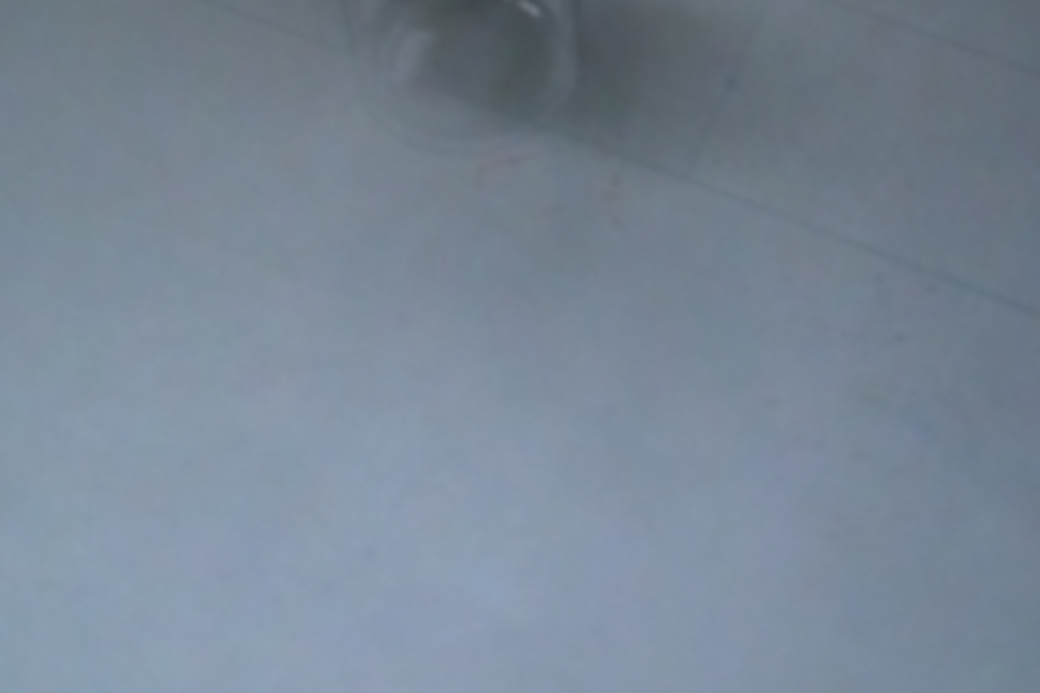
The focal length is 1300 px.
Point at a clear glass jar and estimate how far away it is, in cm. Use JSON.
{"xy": [490, 58], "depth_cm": 38.2}
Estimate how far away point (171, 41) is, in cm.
44.4
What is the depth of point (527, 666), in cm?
35.5
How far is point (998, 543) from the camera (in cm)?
38.0
